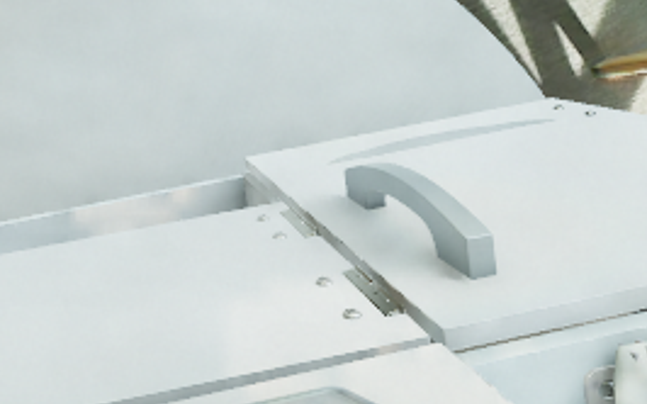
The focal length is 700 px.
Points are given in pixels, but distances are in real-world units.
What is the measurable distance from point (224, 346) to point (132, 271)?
97 mm

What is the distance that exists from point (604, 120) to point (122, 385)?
39.4cm

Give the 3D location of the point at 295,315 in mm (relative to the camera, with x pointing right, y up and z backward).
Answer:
(-14, -44, -297)

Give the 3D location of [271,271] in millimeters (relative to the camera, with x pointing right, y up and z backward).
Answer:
(-27, -31, -340)

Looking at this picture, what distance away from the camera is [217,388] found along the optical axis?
0.26 metres

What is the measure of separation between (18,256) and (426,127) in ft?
1.05

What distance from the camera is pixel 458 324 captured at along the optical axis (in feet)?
0.91

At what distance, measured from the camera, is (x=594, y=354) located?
0.29 metres

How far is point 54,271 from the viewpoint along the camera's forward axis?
35.8 cm

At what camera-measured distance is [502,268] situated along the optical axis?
1.049 feet

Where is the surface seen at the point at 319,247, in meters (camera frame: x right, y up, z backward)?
(-0.005, -0.021, -0.364)

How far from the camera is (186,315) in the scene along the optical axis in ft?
0.99

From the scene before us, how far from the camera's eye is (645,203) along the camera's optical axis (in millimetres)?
377

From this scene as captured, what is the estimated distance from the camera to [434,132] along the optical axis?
0.55m

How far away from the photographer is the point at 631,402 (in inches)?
11.01
